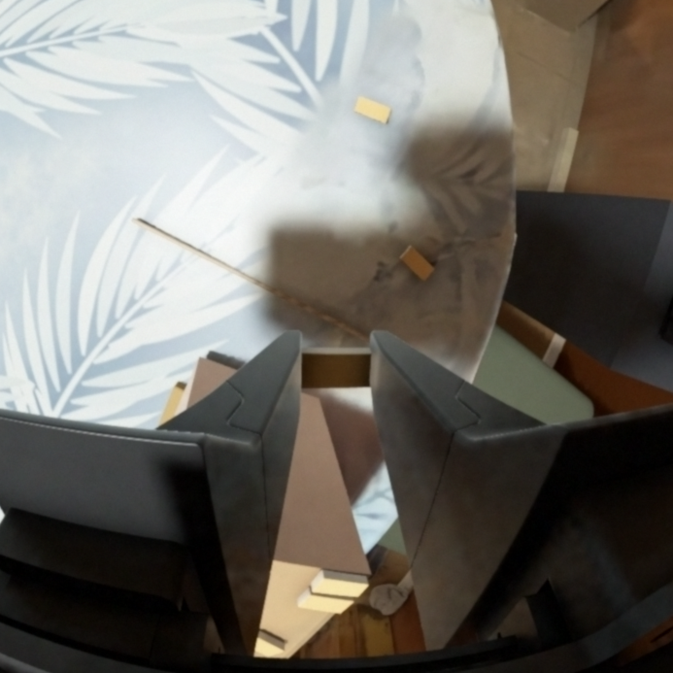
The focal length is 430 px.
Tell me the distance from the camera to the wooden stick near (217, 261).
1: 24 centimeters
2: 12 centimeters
1
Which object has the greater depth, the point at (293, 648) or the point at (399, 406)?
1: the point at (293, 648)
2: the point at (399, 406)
1
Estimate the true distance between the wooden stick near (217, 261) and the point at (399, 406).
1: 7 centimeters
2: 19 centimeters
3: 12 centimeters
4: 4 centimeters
2
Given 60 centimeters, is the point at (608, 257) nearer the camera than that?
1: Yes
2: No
1
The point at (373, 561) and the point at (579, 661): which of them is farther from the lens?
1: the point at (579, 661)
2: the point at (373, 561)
2
